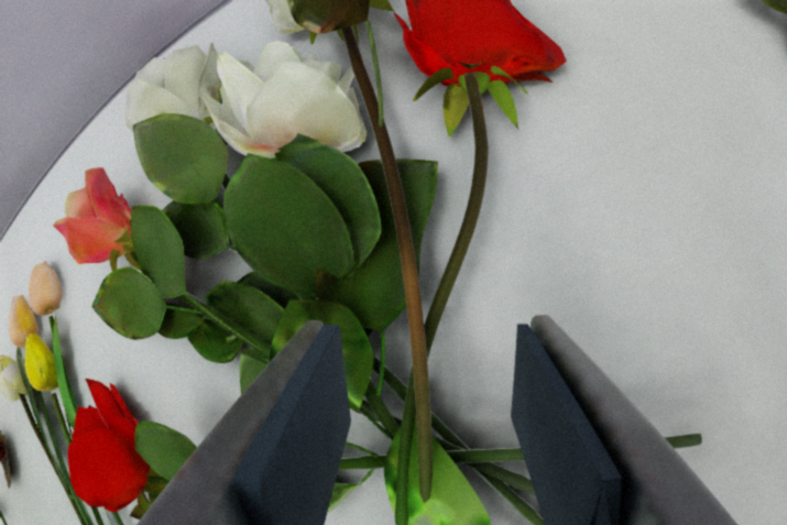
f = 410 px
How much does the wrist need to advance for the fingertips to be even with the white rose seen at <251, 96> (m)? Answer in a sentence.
Along the tool axis, the white rose seen at <251, 96> sits beyond the tool tip by 0.100 metres.
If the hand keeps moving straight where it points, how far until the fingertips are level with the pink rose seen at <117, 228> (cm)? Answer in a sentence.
Projected onto the approach axis, the distance from the fingertips to the pink rose seen at <117, 228> comes to 10.5 centimetres.
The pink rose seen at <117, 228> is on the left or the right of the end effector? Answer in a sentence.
To grasp the pink rose seen at <117, 228>, the jaws have to slide left.
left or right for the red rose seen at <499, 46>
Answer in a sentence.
Relative to my fingers, the red rose seen at <499, 46> is on my right.
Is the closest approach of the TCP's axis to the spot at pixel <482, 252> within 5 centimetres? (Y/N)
Y
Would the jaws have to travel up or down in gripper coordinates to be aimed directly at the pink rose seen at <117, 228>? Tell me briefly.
Move the gripper up.
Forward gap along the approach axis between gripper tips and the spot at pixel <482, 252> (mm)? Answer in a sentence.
Along the tool axis, the spot at pixel <482, 252> sits beyond the tool tip by 101 millimetres.
